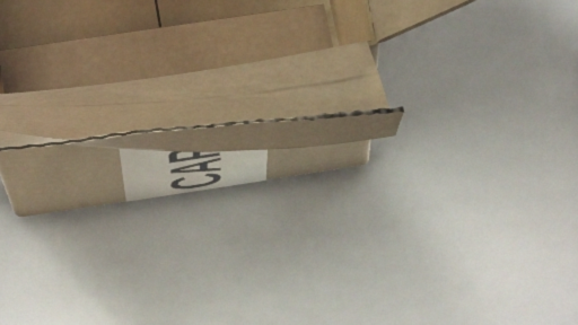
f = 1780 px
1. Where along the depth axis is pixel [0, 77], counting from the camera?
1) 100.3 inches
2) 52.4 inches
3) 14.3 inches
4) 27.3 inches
4)
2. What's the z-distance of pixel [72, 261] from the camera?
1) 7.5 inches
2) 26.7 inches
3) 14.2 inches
2)
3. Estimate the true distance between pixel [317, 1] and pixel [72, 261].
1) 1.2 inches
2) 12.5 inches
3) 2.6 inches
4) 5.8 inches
4)
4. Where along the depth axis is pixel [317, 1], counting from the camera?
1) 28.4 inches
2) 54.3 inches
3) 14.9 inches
1)
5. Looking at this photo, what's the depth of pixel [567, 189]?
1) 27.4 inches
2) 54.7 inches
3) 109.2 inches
1)
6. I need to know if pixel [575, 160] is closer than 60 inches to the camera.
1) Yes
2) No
1)
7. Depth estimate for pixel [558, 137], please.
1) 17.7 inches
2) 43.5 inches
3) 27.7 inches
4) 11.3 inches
3)
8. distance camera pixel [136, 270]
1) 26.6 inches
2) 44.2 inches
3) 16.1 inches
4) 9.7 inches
1)
